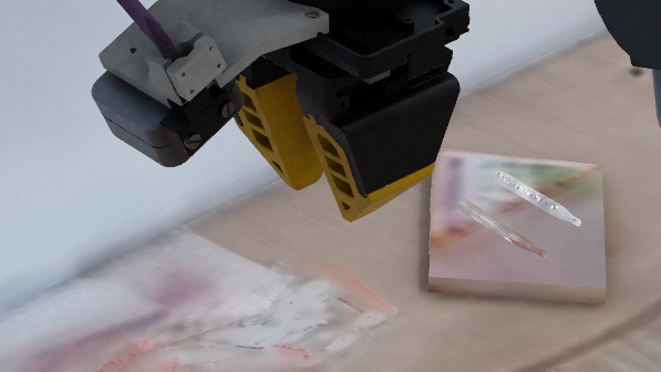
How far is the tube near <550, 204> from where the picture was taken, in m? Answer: 1.36 meters
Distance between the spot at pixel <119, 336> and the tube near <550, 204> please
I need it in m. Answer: 0.24 meters
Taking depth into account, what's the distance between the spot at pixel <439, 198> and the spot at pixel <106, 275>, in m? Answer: 0.18 meters
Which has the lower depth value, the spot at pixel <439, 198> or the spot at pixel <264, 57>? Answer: The spot at pixel <264, 57>
